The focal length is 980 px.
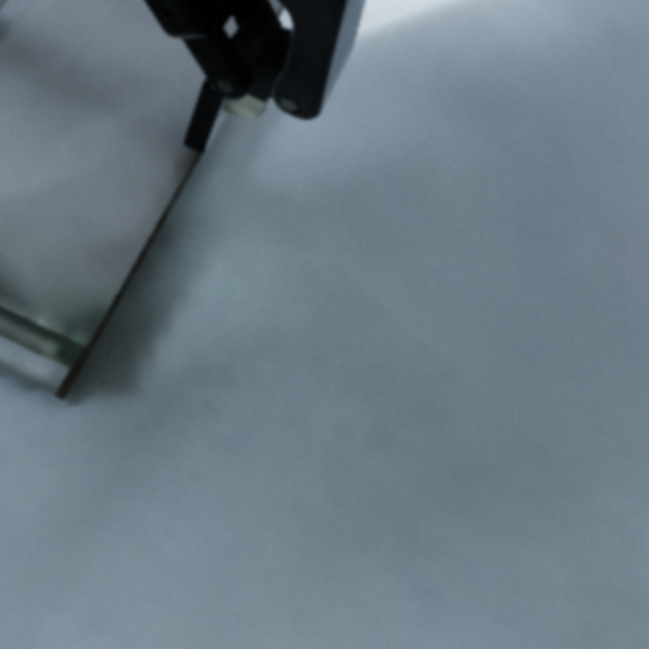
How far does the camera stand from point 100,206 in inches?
11.43

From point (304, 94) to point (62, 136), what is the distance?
0.09 meters

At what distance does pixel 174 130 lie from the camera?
0.31 m

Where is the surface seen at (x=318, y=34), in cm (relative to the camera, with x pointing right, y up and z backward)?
(-0.1, 6.9, -22.8)

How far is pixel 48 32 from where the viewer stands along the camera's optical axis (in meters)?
0.31

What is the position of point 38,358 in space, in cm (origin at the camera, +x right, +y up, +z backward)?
(-8.2, -0.9, -28.3)

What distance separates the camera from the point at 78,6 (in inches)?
12.31

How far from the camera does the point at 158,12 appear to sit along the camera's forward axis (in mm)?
237

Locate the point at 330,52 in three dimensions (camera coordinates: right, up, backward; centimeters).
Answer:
(0.1, 6.6, -23.2)

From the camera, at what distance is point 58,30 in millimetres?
308

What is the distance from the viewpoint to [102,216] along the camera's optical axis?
0.950 feet

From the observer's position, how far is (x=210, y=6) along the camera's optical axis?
240mm

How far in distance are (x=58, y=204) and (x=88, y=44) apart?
0.195ft

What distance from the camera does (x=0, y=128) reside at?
0.29 metres
